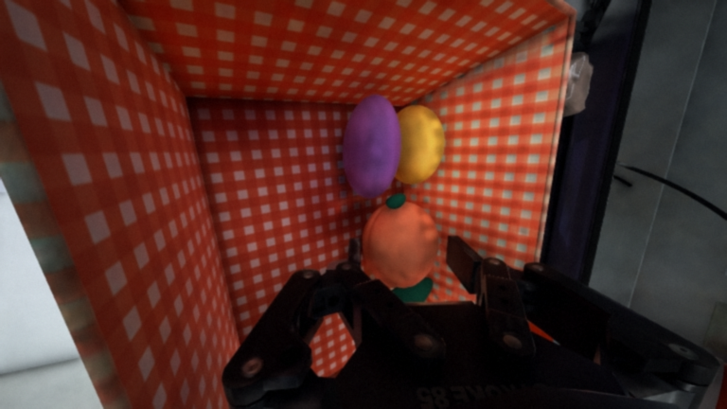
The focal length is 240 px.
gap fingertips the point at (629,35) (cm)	22.2
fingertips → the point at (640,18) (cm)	22.0
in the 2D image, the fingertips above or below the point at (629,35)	below
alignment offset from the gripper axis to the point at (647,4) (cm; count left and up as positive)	-15.8, 16.0
